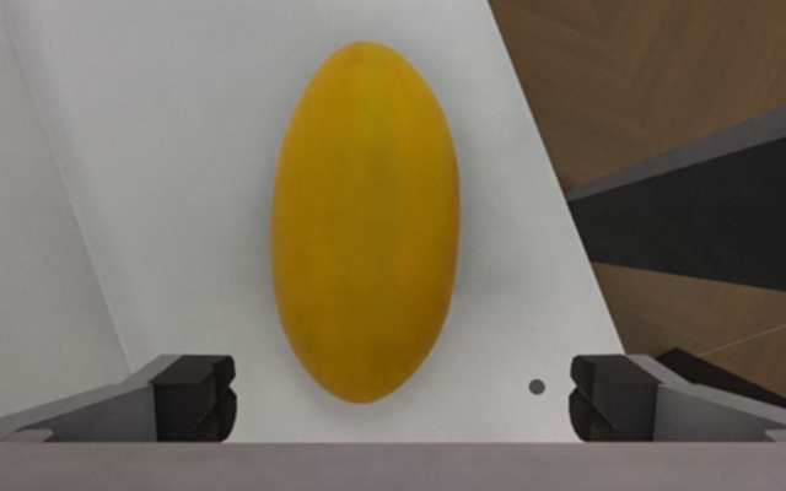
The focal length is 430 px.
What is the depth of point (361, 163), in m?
0.114
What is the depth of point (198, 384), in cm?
7.8
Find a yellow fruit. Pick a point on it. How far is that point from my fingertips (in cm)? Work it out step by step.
Where the fingertips would meet: pixel (402, 383), depth: about 9.7 cm
Yellow fruit: pixel (383, 129), depth: about 11.6 cm
Ahead = object depth - fingertip depth = 11.6 - 9.7 = 1.9 cm
Right of the fingertips: about -0.5 cm
Down from the fingertips: about -6.3 cm
Total distance = sqrt(ahead^2 + right^2 + down^2) = sqrt(1.9^2 + (-0.5)^2 + (-6.3)^2) = 6.6 cm
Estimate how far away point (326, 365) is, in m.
0.121
